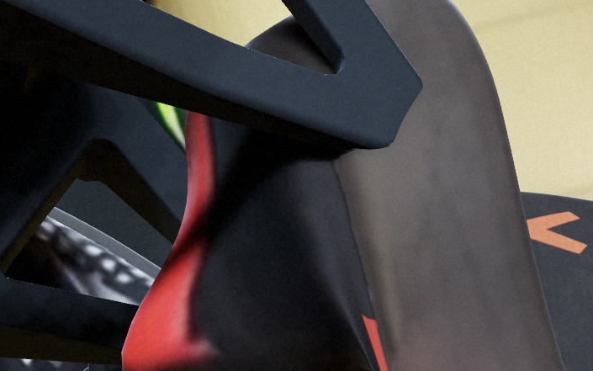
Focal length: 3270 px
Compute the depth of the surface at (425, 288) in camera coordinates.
515mm.
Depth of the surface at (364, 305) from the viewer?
517mm.
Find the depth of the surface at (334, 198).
526mm.
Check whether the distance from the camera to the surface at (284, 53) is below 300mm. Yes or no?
No.
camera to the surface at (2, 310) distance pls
600mm.
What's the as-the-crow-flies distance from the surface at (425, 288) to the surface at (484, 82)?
40mm.
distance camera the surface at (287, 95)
524mm.
